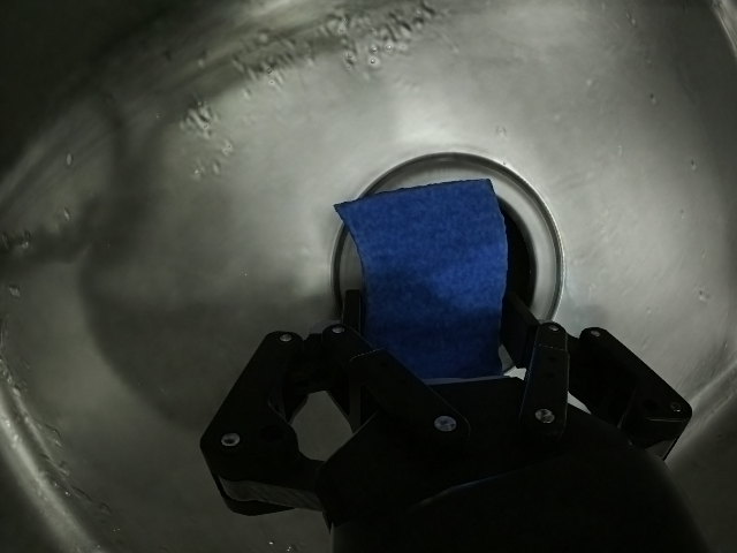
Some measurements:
If I drew a straight line from the point at (x=483, y=338) to the point at (x=424, y=270), how long would it be? I need it in cm.

4.1 centimetres

The point at (x=91, y=92) is how far from the camera? I need it in cm.

I'd estimate 12.9 centimetres.

How far from the camera would you say the point at (x=424, y=270) is? I need it in cm.

Its depth is about 14.5 centimetres.

What depth would a depth sensor at the camera report for the point at (x=471, y=228)? I need it in cm.

It's roughly 14.4 centimetres from the lens.

Which is more close to camera, the point at (x=157, y=543) or the point at (x=531, y=129)?

The point at (x=531, y=129) is closer.

how far the point at (x=531, y=129) from the point at (x=157, y=543)
I need it in cm.

Around 37.2 centimetres, point to point.

Need to know if the point at (x=485, y=475) is further from the camera than the point at (x=483, y=338).

nope

What's the distance between the point at (x=485, y=475) and the point at (x=471, y=228)? I need it in cm.

approx 10.3 centimetres

